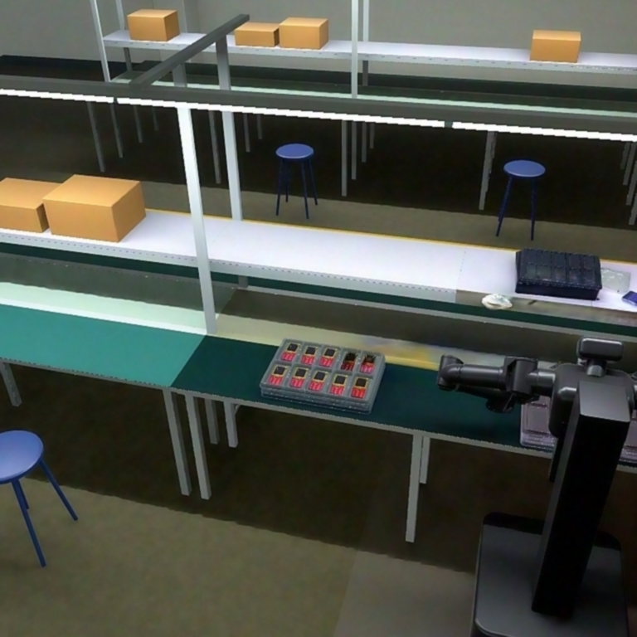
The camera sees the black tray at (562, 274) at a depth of 3.06 meters.
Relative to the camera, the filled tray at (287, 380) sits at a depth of 3.19 meters.
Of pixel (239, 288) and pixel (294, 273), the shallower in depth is pixel (294, 273).
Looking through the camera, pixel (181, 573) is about 3.35 meters away.
